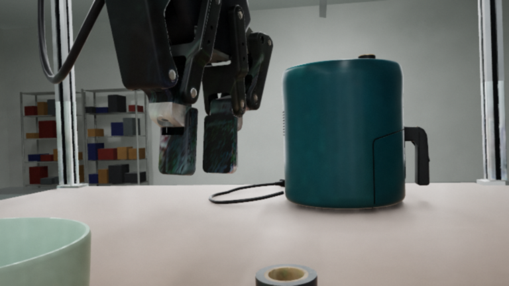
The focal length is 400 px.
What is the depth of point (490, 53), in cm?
97.7
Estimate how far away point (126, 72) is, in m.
0.204
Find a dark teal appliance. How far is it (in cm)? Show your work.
Position in the image: (343, 156)
Opposite edges: (353, 58), (358, 209)
Size in pixels = √((358 - 353)² + (209 - 58)²) = 151 px
Real size ≈ 25.1 cm
Distance = focal length · real size / size in pixels = 400 · 25.1 / 151 = 66.5 cm
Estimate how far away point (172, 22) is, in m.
0.224
